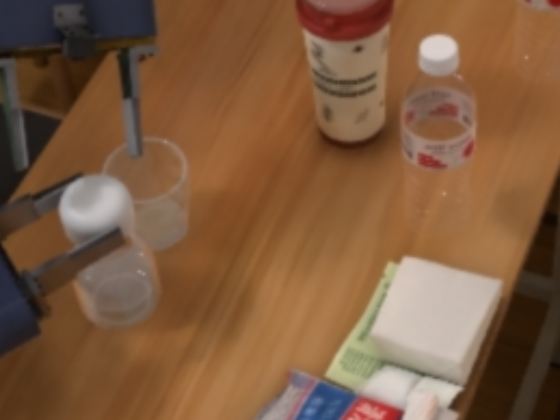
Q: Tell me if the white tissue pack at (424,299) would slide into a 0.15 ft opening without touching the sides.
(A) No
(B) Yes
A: A
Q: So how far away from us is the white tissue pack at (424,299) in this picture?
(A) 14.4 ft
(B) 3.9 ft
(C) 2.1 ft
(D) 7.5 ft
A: B
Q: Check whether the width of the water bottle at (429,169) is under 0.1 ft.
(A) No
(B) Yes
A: A
